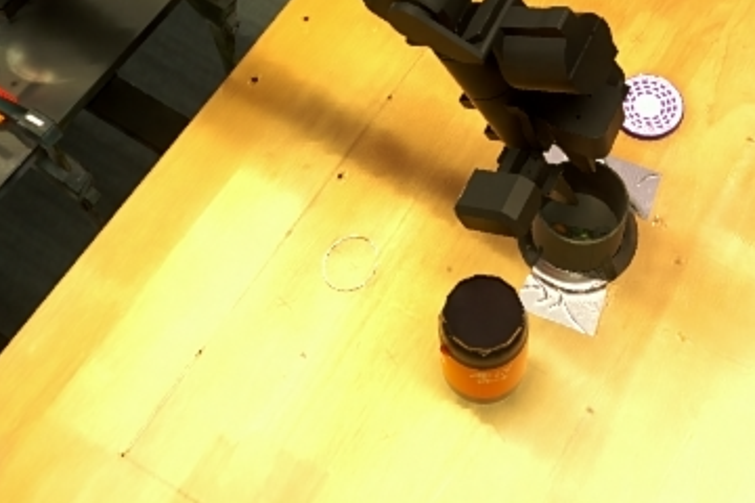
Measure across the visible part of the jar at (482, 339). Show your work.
True size ≈ 6.8 cm
Edges: (438, 339), (527, 339)
Apparent size = 527 − 438 = 89 px
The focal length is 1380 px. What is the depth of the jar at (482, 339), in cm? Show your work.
Distance from the camera = focal length × true size / apparent size = 1380 × 6.8 / 89 = 105.4 cm
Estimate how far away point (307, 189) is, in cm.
123.9
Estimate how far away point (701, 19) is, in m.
1.318
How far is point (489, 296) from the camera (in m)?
1.053
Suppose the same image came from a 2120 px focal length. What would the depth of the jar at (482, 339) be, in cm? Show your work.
Distance from the camera = focal length × true size / apparent size = 2120 × 6.8 / 89 = 162.0 cm
